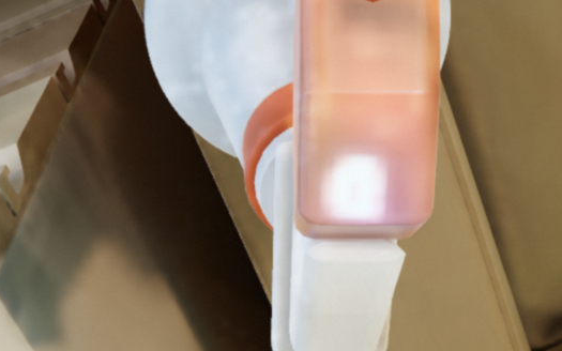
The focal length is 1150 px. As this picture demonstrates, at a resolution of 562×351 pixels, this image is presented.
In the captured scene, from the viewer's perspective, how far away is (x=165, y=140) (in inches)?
32.63

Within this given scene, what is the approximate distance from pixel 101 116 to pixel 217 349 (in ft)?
0.57

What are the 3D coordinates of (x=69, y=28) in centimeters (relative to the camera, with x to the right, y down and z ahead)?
(-13.8, -9.5, 75.4)

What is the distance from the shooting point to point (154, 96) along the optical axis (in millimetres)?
844

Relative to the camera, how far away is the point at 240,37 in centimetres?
26.8

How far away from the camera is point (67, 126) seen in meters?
0.65

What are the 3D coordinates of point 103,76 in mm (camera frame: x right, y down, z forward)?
(-115, -63, 746)

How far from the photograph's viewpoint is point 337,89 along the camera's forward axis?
0.499 ft

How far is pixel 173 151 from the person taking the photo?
84.0 centimetres

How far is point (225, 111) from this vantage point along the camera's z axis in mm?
263

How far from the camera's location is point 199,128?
323 mm

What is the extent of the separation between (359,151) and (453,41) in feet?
1.98

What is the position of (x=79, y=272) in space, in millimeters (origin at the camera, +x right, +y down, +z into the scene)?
(-103, 50, 587)

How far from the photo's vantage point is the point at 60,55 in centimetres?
71.0
